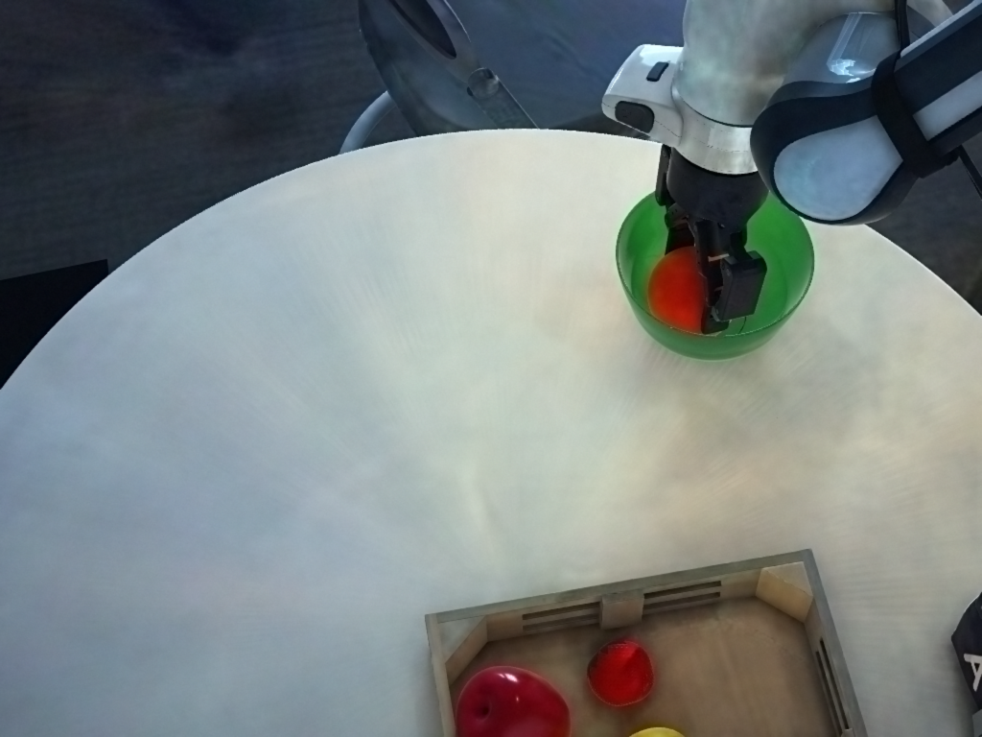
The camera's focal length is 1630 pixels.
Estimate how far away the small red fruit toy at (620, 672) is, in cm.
113.6
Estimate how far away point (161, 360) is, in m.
1.33
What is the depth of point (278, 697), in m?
1.18
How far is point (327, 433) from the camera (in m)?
1.29
